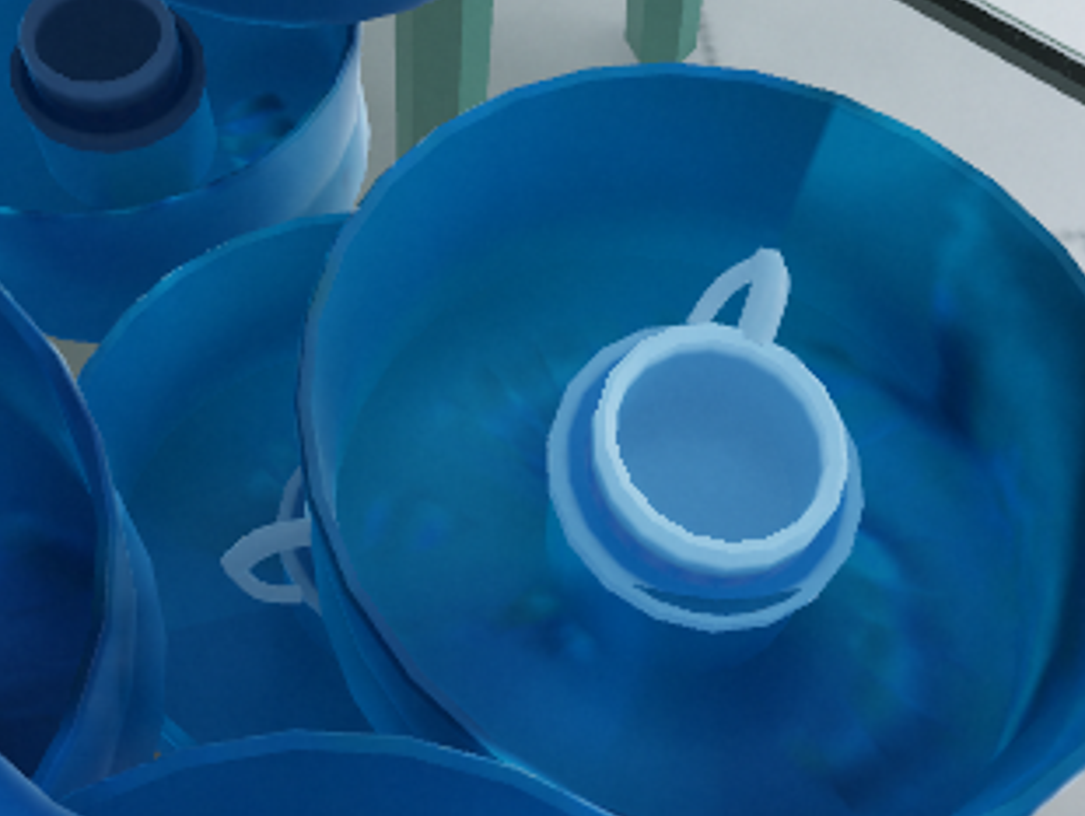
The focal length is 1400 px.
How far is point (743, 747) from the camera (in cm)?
10.2
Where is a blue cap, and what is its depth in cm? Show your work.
Location: (659, 393)
Endpoints: (568, 790), (917, 129)
Size in pixels = sqrt((917 - 568)^2 + (790 - 129)^2) = 747 px
Actual size ≈ 5.5 cm
Depth = focal length * actual size / size in pixels = 1400 * 5.5 / 747 = 10.3 cm
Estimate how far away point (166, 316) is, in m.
0.126
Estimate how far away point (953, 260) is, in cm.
10.6
